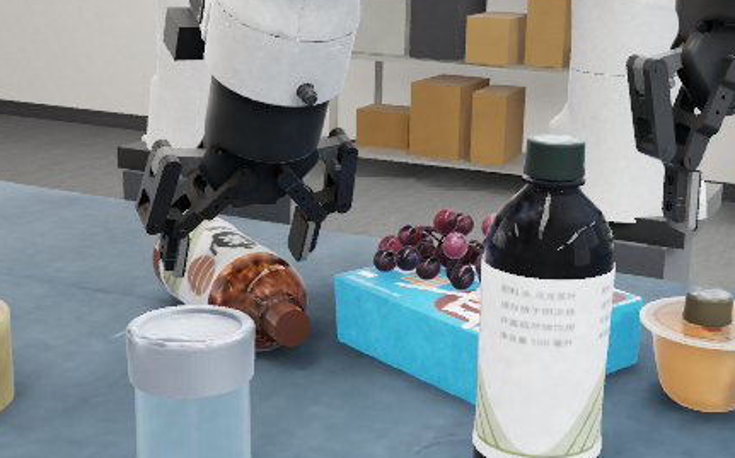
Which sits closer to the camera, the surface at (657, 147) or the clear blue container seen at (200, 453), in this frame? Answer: The clear blue container seen at (200, 453) is nearer.
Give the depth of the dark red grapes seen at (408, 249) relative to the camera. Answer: Roughly 29.4 inches.
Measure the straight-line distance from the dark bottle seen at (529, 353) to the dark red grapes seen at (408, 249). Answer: About 8.9 inches, straight-line.
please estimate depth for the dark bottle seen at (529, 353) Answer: It's about 21.0 inches away.
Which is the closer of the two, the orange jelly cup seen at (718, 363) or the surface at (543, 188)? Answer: the surface at (543, 188)
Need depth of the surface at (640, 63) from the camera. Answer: I'd say 23.6 inches.
